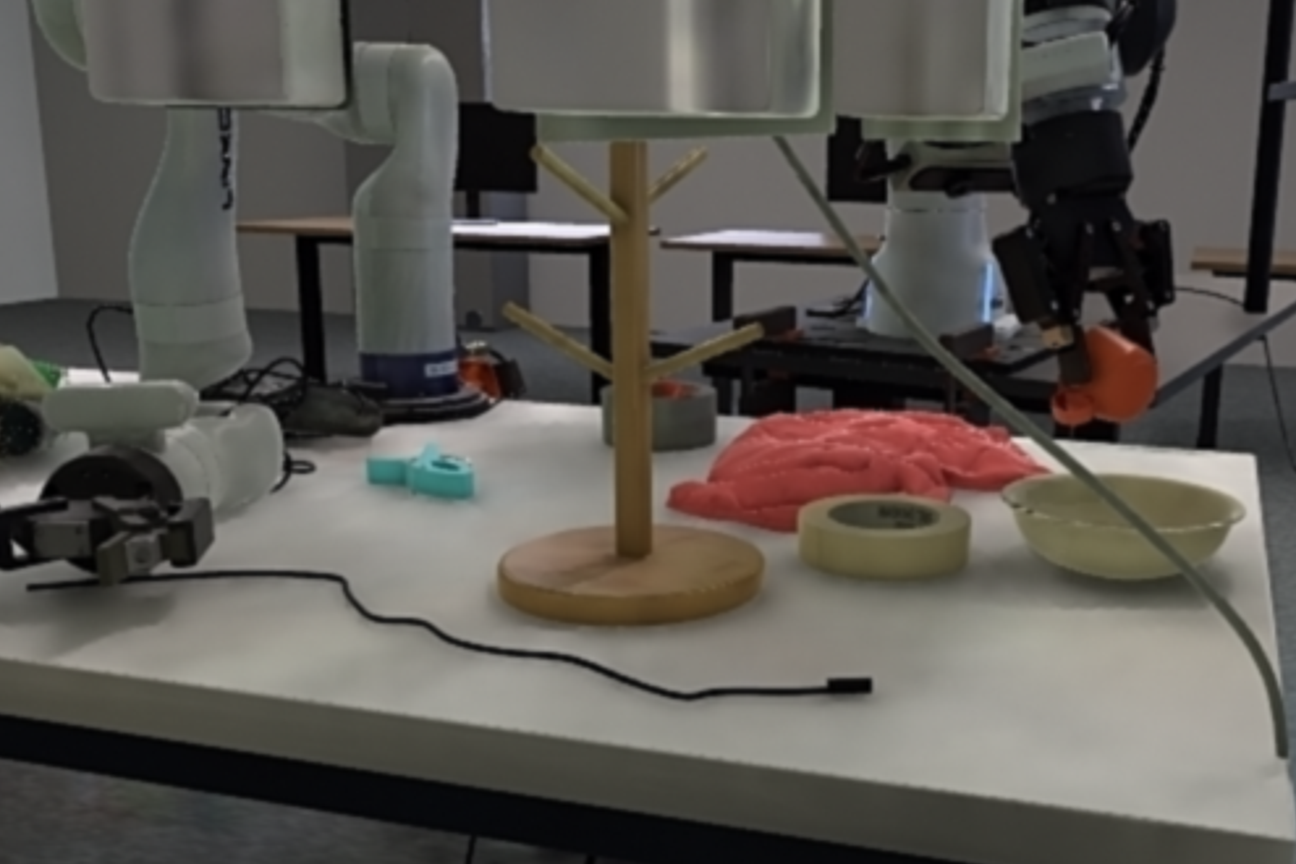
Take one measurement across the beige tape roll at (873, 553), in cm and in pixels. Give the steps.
Real size: about 11.1 cm
Edges: (799, 538), (971, 538)
Size in the image = 971 - 799 = 172 px
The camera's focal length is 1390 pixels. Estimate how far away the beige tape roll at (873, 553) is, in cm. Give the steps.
Depth = focal length * real size / size in the image = 1390 * 11.1 / 172 = 89.7 cm
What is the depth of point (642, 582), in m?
0.802
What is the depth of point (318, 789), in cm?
81.1
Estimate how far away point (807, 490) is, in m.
1.015
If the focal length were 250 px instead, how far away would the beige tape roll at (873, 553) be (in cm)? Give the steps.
Depth = focal length * real size / size in the image = 250 * 11.1 / 172 = 16.1 cm
